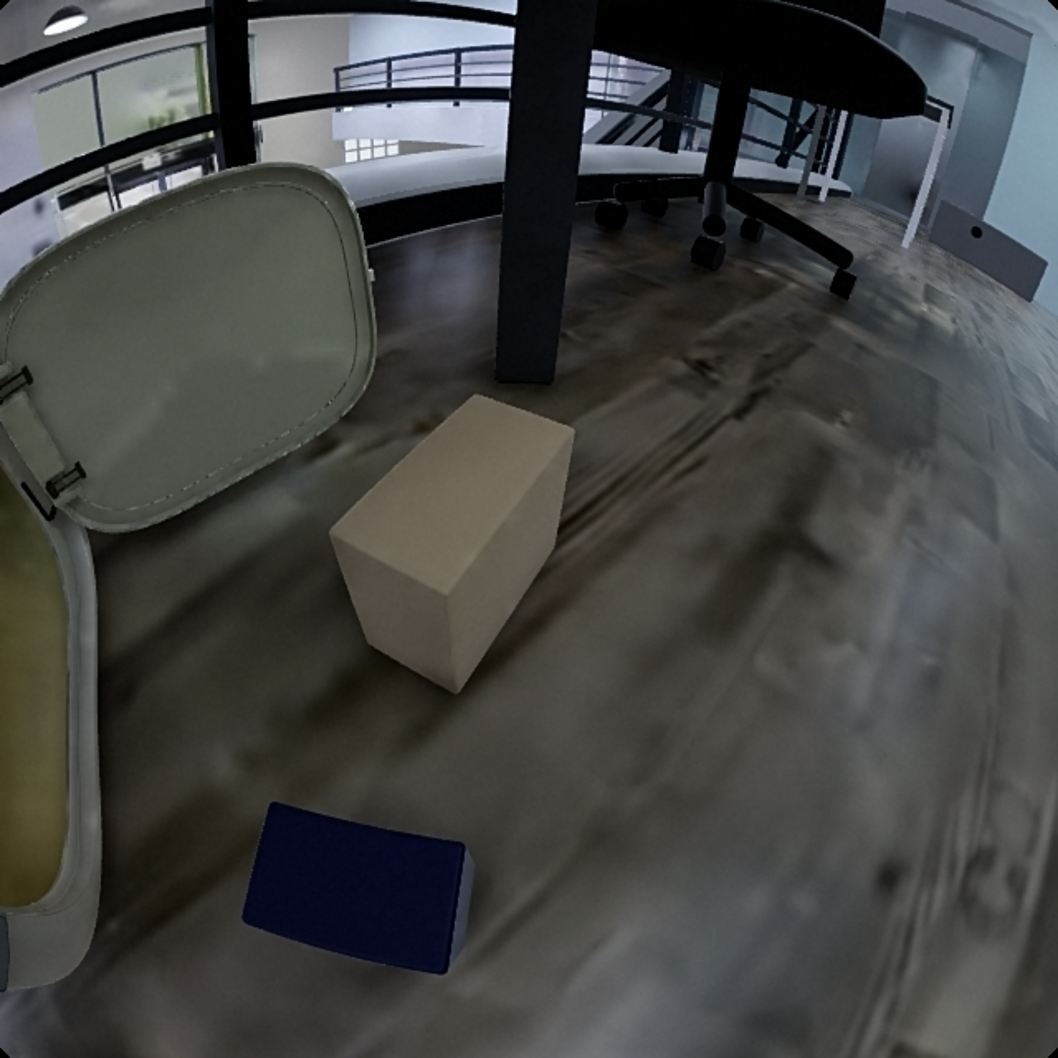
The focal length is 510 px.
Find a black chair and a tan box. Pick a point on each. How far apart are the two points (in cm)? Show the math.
Black chair: pixel (809, 61), depth: about 38.7 cm
Tan box: pixel (455, 590), depth: about 17.9 cm
Offset in the image plane: about 73.4 cm
Depth offset = 38.7 - 17.9 = 20.8 cm
Straight-line distance = sqrt(offset in the image plane^2 + depth offset^2) = sqrt(73.4^2 + 20.8^2) = 76.3 cm
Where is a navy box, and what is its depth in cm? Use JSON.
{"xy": [290, 896], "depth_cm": 10.6}
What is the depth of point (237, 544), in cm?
29.2
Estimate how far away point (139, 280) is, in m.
0.19
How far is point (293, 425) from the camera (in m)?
0.31
